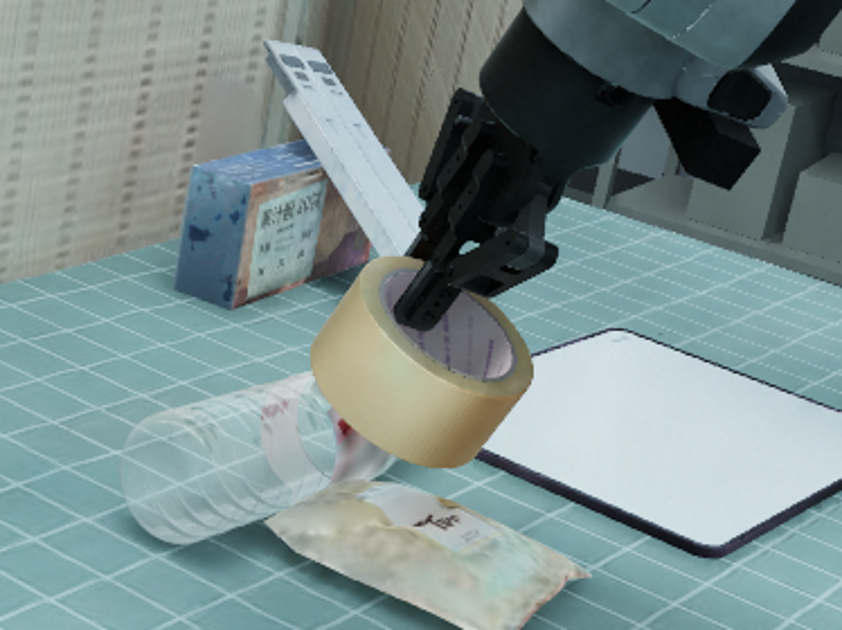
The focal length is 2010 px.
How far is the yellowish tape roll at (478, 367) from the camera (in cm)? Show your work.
Real size ≈ 9.5 cm
Edges: (337, 306), (502, 420)
Size in pixels = sqrt((502 - 337)^2 + (420 - 306)^2) = 201 px
Depth = focal length * real size / size in pixels = 2010 * 9.5 / 201 = 95.0 cm
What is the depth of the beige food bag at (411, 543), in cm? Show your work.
Real size ≈ 12.8 cm
Edges: (308, 496), (544, 604)
Size in pixels = sqrt((544 - 308)^2 + (604 - 496)^2) = 260 px
Depth = focal length * real size / size in pixels = 2010 * 12.8 / 260 = 99.0 cm
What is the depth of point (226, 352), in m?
1.26
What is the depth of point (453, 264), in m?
0.96
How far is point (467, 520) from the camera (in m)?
1.00
